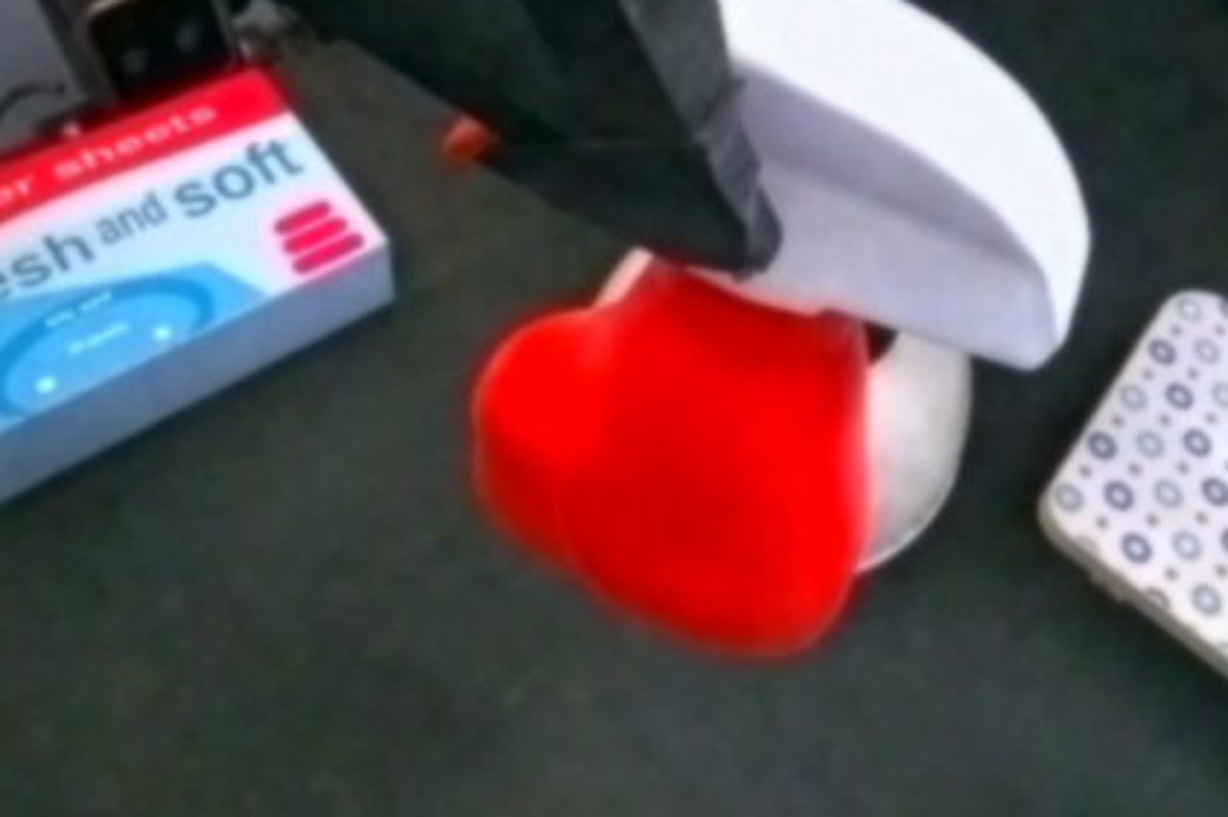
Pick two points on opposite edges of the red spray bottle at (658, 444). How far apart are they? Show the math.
True span ≈ 7.2 cm
Edges: (476, 389), (868, 509)
Span in the image = √((868 − 476)² + (509 − 389)²) = 410 px
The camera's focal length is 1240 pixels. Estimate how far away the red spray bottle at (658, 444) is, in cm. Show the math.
Depth = focal length × true span / span in the image = 1240 × 7.2 / 410 = 21.8 cm
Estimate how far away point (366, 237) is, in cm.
36.6
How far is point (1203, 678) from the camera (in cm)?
37.4
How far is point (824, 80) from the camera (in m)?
0.135
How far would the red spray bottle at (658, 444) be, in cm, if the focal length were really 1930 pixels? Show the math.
Depth = focal length × true span / span in the image = 1930 × 7.2 / 410 = 33.9 cm
